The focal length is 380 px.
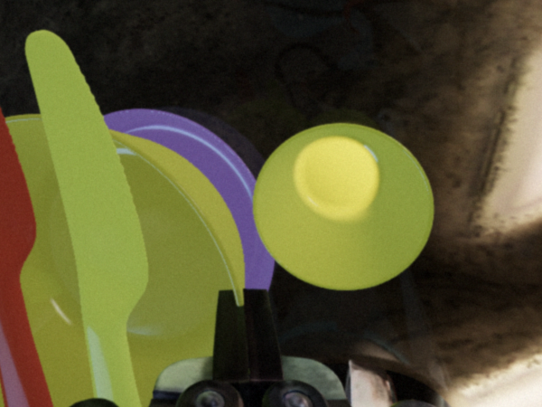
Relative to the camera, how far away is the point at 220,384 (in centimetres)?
7.2

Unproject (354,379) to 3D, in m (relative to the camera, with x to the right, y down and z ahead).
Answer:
(0.041, 0.090, 0.211)

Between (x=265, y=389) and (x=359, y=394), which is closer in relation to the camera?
(x=265, y=389)

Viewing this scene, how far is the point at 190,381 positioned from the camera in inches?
3.13

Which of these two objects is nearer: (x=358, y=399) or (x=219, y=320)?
(x=219, y=320)

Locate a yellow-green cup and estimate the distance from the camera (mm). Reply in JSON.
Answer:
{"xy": [380, 218], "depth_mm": 226}

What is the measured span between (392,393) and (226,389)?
16.7 centimetres

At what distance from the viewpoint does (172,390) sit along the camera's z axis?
3.01 inches

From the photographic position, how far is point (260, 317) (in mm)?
98

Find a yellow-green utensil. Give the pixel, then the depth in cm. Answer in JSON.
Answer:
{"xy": [115, 263], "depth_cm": 10.2}

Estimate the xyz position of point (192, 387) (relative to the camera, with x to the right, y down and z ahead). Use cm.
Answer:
(-1.5, 3.3, 7.1)

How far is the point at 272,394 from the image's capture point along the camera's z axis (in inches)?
2.76

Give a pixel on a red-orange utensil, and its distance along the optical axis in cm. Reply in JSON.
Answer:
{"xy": [23, 400], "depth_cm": 11.7}

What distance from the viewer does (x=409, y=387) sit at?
0.912ft

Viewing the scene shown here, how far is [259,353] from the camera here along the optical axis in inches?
3.35

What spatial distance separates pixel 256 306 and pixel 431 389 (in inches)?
9.19

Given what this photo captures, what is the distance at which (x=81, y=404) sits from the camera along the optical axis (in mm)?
65
